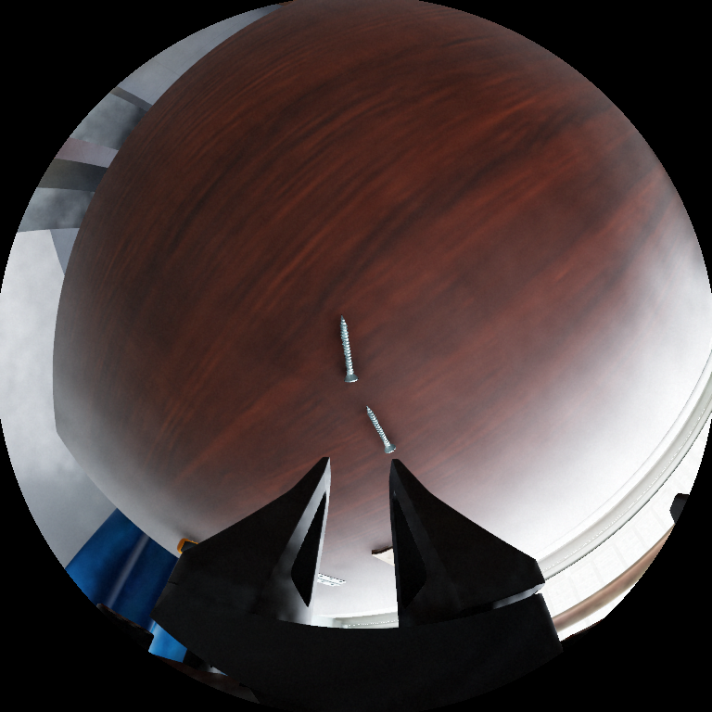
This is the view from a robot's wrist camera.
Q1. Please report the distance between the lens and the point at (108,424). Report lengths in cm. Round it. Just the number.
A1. 17

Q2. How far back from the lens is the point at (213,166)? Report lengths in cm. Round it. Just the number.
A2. 10

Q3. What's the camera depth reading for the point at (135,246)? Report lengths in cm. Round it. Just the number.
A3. 11

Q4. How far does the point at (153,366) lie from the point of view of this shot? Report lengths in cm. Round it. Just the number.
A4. 14

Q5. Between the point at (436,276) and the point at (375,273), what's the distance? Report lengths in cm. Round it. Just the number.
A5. 3

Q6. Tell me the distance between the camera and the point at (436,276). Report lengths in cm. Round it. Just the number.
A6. 12

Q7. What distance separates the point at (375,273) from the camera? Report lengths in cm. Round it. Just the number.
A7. 12

